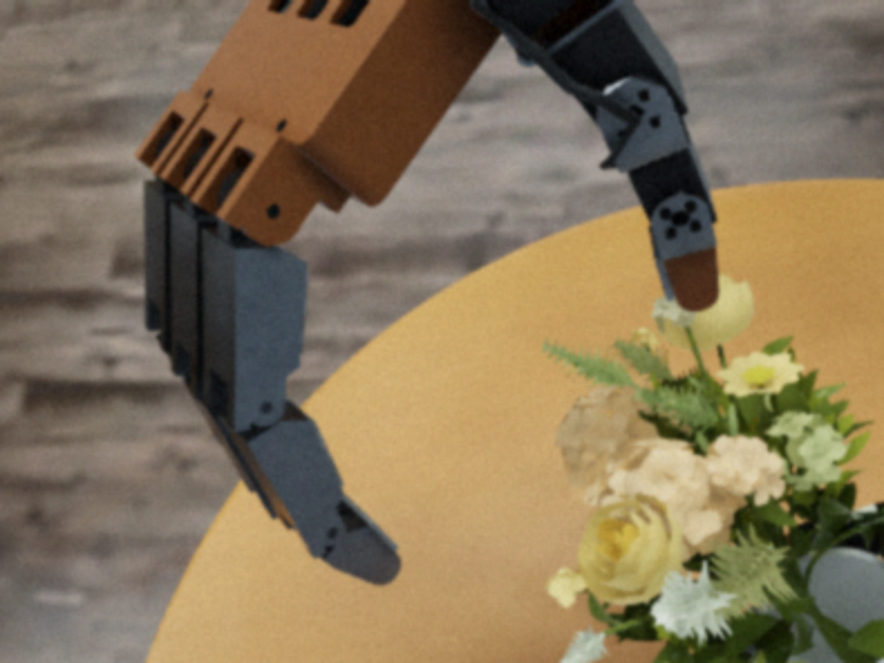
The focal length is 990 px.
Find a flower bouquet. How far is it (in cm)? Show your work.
Position in the image: (672, 469)
Endpoints: (550, 595), (870, 435)
Size in pixels = sqrt((870 - 550)**2 + (595 - 435)**2) = 358 px
Real size ~ 15.7 cm
Distance = focal length * real size / size in pixels = 990 * 15.7 / 358 = 43.4 cm
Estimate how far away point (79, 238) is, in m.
1.982
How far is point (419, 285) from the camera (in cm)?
174.9
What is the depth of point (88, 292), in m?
1.914
